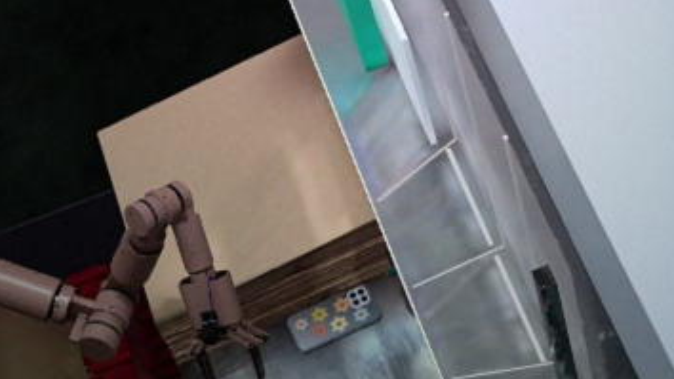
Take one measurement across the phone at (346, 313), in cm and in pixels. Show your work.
Real span ≈ 15.8 cm
Edge pixels: (293, 337), (375, 300)
Apparent span = √((375 - 293)² + (337 - 300)²) = 90 px
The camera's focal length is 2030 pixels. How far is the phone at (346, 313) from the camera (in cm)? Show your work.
Depth = focal length · real span / apparent span = 2030 · 15.8 / 90 = 356.4 cm
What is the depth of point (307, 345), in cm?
356.7
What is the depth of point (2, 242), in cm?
400.5
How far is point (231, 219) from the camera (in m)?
3.583
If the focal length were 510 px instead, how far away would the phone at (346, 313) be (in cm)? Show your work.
Depth = focal length · real span / apparent span = 510 · 15.8 / 90 = 89.5 cm
